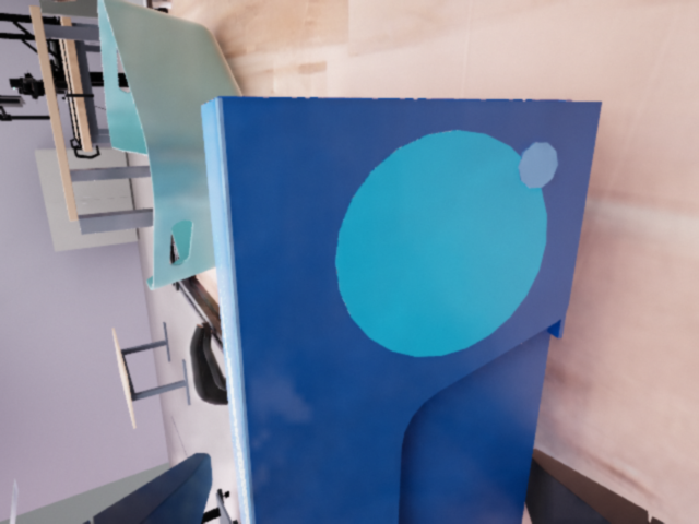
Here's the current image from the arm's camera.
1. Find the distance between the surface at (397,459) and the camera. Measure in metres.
0.09 m
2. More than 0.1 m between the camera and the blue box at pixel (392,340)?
no
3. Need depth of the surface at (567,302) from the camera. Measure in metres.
0.09 m
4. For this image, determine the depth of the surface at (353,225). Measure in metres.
0.07 m
